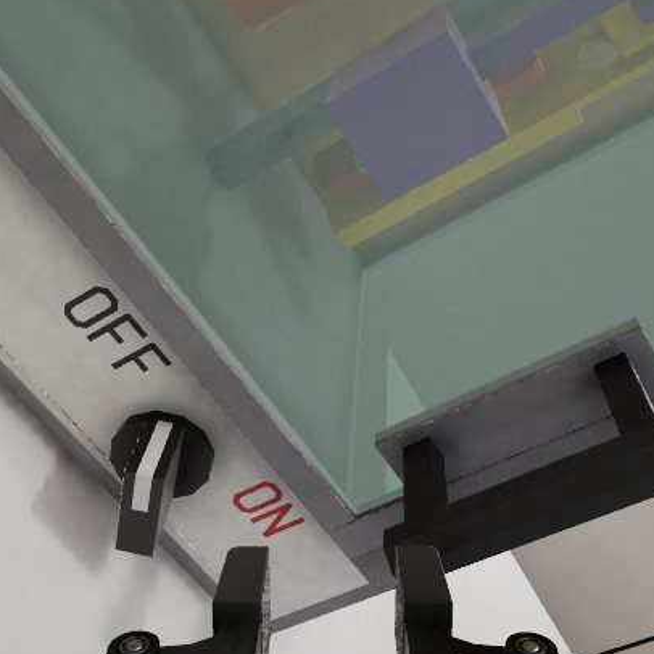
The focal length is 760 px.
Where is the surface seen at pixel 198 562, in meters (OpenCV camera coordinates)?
(-0.039, 0.071, 0.238)

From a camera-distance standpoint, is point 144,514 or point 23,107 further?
point 144,514

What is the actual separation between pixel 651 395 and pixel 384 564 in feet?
0.310

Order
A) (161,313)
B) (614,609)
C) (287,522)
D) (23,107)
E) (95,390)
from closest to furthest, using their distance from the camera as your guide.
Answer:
(23,107)
(161,313)
(95,390)
(287,522)
(614,609)

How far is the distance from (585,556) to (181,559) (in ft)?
1.349

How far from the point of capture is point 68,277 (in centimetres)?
18.7

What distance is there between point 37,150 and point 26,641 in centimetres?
11.3

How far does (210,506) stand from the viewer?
0.739 feet

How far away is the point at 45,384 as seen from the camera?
0.206 meters

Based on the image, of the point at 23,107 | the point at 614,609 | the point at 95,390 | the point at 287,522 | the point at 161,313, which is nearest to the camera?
the point at 23,107

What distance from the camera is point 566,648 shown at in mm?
580

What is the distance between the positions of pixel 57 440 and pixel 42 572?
1.47 inches

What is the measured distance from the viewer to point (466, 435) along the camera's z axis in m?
0.196

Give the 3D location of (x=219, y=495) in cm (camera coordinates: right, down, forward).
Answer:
(-3.1, 4.8, 22.3)

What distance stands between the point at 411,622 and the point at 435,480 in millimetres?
59

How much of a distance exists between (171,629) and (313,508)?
5.7cm

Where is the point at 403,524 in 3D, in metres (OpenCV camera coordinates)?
(0.017, 0.044, 0.174)

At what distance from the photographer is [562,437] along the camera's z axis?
19.3 cm

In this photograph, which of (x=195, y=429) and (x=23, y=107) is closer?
(x=23, y=107)

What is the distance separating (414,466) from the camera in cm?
19.1

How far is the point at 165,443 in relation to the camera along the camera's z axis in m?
0.198

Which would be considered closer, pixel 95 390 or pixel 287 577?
pixel 95 390

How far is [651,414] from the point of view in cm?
16.0
